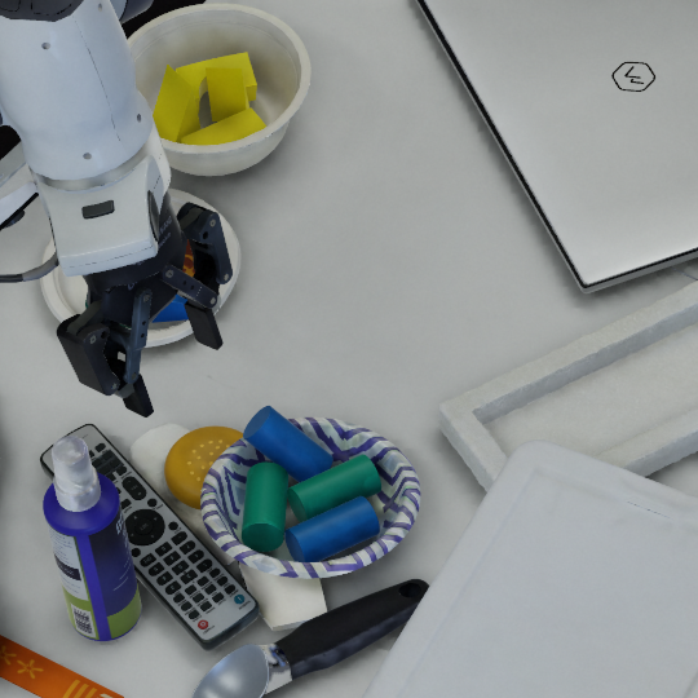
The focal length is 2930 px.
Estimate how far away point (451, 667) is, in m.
1.834
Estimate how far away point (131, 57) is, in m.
1.838
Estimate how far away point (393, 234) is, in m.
2.198
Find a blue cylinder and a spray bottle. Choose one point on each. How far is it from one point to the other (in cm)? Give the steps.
Blue cylinder: at (319, 543), depth ~ 200.0 cm
Spray bottle: at (82, 559), depth ~ 193.8 cm
Offset across the image ~ 16.4 cm
Depth offset = 200.0 - 193.8 = 6.2 cm
Straight-line distance = sqrt(offset across the image**2 + depth offset**2) = sqrt(16.4**2 + 6.2**2) = 17.5 cm
